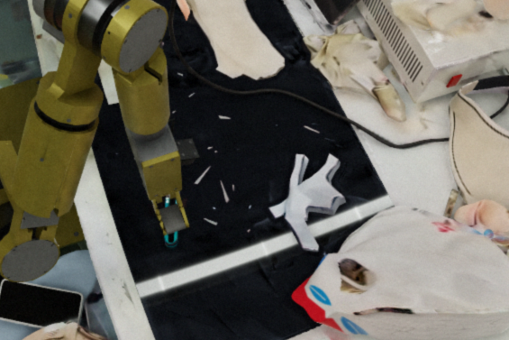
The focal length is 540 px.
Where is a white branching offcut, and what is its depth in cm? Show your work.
Position in the image: (322, 197)
Endpoints: (289, 187), (335, 211)
Apparent size = sqrt((335 - 289)^2 + (211 - 187)^2) = 52 px
Actual size: about 7.9 cm
Depth = focal length * actual size / apparent size = 540 * 7.9 / 52 = 82.0 cm
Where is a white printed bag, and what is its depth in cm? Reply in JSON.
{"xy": [458, 298], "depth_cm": 68.0}
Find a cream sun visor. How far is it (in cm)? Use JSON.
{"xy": [495, 161], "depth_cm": 83.3}
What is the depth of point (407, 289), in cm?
67.5
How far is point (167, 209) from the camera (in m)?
0.64
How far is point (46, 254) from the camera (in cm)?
55.3
